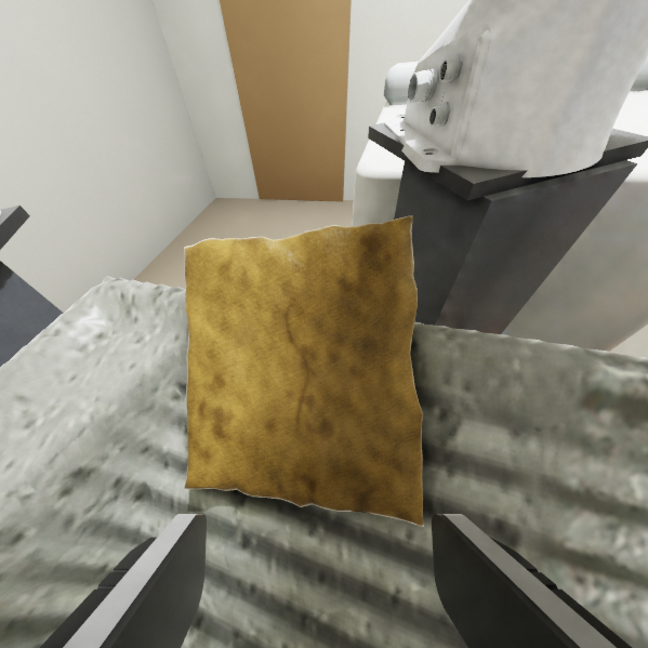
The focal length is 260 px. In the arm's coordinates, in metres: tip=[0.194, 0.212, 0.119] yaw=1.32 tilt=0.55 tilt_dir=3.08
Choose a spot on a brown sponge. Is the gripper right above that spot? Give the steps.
Brown sponge: pixel (334, 352)
Spot straight below the gripper: (327, 547)
Error right in the image ≈ 0.010 m
Error up in the image ≈ 0.071 m
Image right, in the arm's axes = (cos(yaw), sin(yaw)) = (cos(1.32), sin(1.32)) = (0.248, 0.969)
Image up, in the arm's axes = (-sin(yaw), cos(yaw)) = (-0.969, 0.248)
Move = error right × image right + error up × image up = 0.010 × (0.248, 0.969) + 0.071 × (-0.969, 0.248) = (-0.066, 0.027) m
Target = tip + move = (0.194, 0.212) + (-0.066, 0.027) = (0.128, 0.239) m
Distance to move = √((-0.066)² + 0.027²) = 0.071 m
Lined up (within 0.02 m)? 0.071 ≥ 0.02, so no
